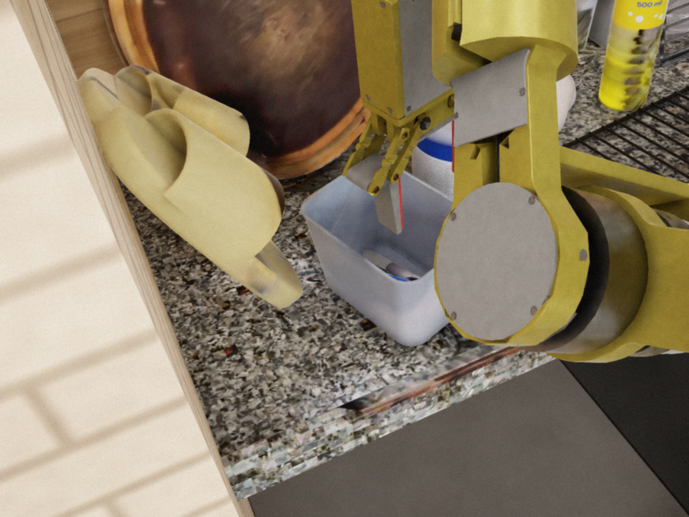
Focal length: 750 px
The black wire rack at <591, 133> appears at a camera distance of 0.912 m.
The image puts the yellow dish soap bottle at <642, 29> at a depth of 0.871 m.
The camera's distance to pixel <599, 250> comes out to 0.320 m.
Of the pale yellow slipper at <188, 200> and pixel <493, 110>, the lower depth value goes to pixel <493, 110>.
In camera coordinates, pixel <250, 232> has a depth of 0.650 m.
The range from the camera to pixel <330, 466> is 1.511 m.
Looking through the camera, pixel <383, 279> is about 0.660 m away.
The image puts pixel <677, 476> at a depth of 1.425 m.
